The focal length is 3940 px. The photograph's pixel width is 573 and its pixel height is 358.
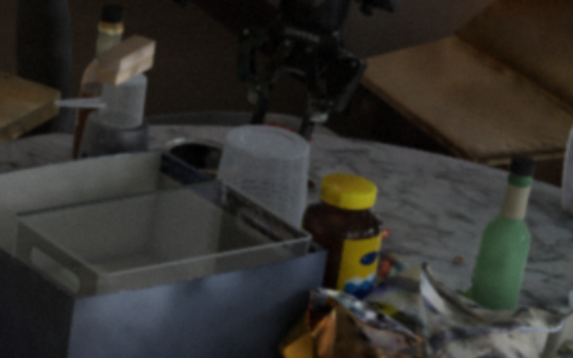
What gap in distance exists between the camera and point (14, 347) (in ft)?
12.214

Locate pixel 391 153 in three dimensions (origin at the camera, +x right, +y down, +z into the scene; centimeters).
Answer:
(11.7, -2.8, 440.7)

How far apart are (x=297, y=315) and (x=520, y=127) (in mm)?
1956

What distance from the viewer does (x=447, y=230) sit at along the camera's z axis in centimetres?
422.5

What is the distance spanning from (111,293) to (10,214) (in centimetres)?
28.5

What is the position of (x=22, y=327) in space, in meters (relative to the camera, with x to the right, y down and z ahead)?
(-0.248, 0.140, 3.708)

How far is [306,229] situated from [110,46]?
1.413 ft

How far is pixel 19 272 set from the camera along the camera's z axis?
12.134 ft

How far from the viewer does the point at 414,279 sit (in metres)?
3.896

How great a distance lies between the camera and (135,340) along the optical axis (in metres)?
3.704

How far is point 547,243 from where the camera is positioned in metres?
4.234

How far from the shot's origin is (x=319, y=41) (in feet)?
13.397

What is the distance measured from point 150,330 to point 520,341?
0.379 metres

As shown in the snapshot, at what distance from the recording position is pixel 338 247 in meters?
3.858

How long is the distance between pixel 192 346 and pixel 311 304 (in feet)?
0.417

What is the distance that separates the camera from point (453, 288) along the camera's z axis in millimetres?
4055

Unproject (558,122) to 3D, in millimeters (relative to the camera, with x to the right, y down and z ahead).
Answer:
(399, -83, 5797)
